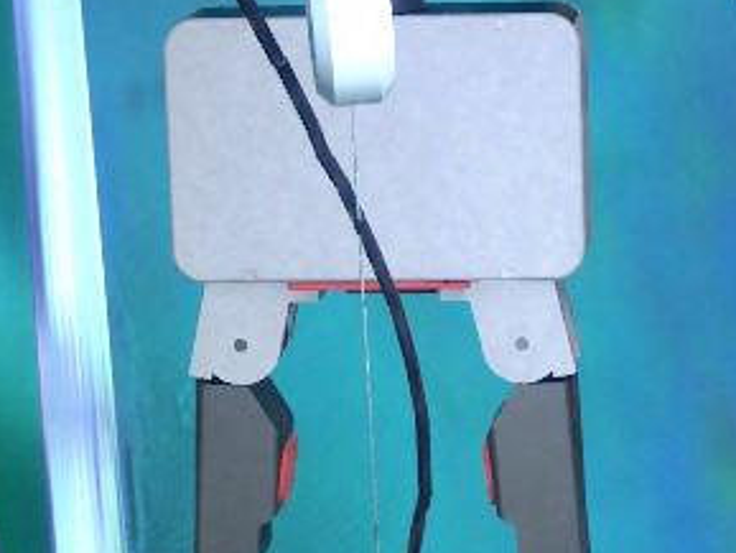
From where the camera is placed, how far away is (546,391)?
5.291ft

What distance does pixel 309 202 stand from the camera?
1.607 m

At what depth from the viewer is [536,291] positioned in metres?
1.605

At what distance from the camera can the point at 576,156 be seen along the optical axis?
1589 mm

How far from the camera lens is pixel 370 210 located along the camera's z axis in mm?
1604

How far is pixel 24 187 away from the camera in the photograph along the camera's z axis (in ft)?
7.487

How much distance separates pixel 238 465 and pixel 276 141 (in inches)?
5.62

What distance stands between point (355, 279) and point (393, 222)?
2.9 cm

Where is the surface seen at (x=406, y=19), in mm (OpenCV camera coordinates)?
(16, -107, 1587)

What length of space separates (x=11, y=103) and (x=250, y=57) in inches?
29.31

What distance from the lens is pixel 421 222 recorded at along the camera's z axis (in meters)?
1.603

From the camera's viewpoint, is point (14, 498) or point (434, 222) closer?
point (434, 222)

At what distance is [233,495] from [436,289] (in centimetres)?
12.6

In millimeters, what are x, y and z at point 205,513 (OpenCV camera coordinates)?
(-70, 102, 1642)

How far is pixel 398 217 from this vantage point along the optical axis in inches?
63.14

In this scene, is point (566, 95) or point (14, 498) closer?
point (566, 95)

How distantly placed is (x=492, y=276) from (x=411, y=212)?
0.044m

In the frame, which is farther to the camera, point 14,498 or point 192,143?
point 14,498

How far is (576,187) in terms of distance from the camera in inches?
62.67

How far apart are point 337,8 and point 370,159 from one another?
1.505ft

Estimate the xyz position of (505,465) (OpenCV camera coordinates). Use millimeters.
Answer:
(59, 80, 1621)
